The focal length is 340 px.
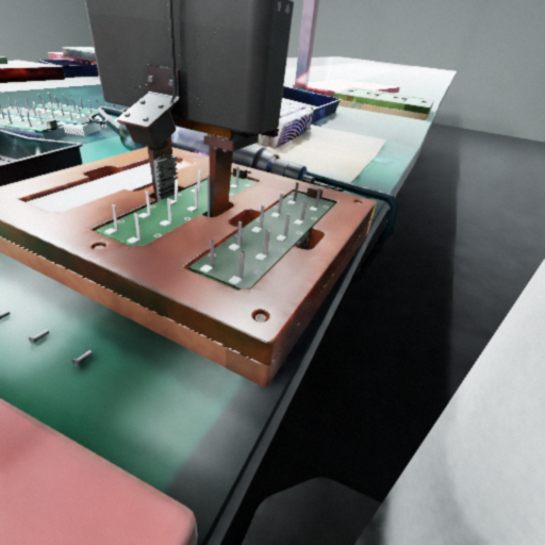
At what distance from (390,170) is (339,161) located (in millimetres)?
83

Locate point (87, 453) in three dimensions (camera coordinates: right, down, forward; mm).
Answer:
(-75, 74, 138)

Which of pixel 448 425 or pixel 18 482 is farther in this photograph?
pixel 448 425

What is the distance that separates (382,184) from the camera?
487mm

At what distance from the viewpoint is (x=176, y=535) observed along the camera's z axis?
4.62 inches

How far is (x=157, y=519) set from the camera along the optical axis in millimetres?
121

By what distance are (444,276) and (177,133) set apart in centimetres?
160.9

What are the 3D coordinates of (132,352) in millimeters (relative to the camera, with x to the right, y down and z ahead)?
(-84, 48, 203)

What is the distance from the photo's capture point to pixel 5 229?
0.25 metres

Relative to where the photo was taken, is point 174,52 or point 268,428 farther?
point 174,52

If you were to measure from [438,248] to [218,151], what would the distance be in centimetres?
193.8

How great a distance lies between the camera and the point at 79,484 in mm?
128

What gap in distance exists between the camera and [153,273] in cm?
20.9

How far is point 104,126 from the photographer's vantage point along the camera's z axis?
603mm

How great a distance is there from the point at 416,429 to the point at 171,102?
108.2 centimetres

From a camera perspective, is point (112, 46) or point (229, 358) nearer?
point (229, 358)

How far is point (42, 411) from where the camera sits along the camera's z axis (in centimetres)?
16.9
